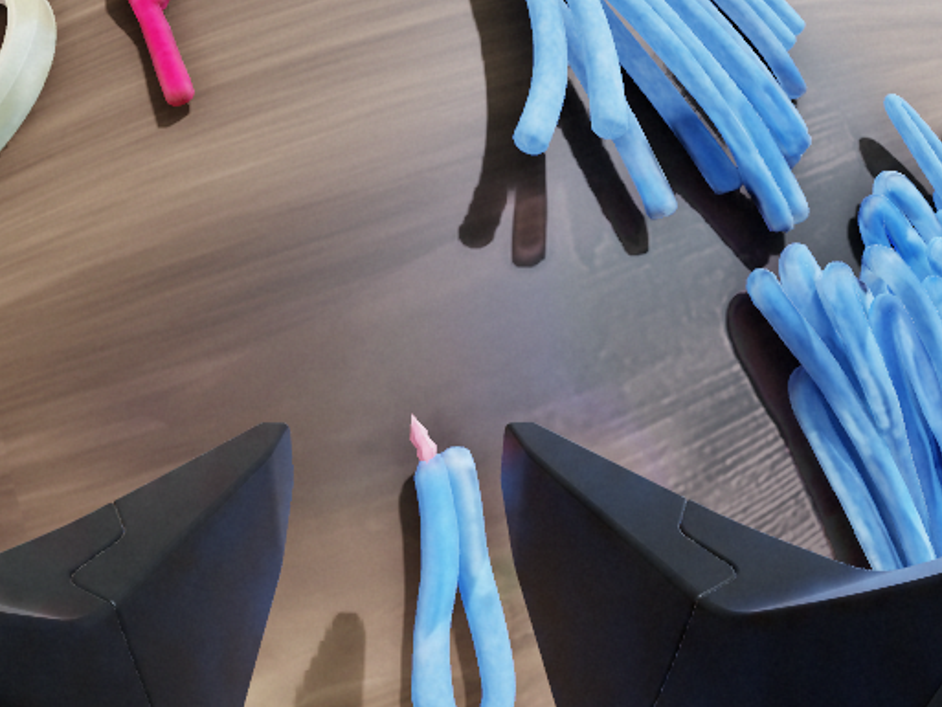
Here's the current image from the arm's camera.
Prompt: Give me the side offset to the folded blue cord at (441, 529), measured from the fingertips. Use mm. Count right as positive.
Response: +10

Prompt: Looking at this wrist-camera photo, should the end effector go up or down to be pointed right at the folded blue cord at (441, 529)?
Response: down

Prompt: Along the approach vector, what's the offset from the TCP to the folded blue cord at (441, 529) in mm?
Response: 27

